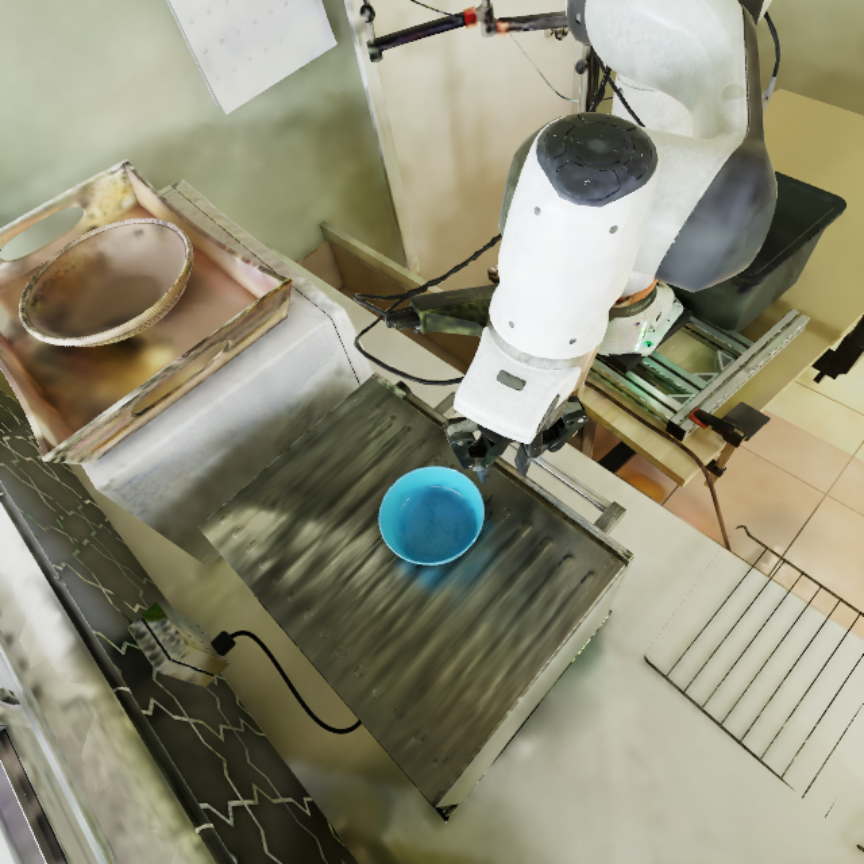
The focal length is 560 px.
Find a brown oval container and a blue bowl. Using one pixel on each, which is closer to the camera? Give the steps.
Brown oval container: pixel (149, 254), depth ≈ 87.2 cm
Blue bowl: pixel (440, 513), depth ≈ 65.5 cm
Comparison: 65.5 < 87.2
Answer: blue bowl
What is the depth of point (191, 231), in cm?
89.1
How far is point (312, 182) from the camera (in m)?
1.394
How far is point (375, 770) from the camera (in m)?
0.751
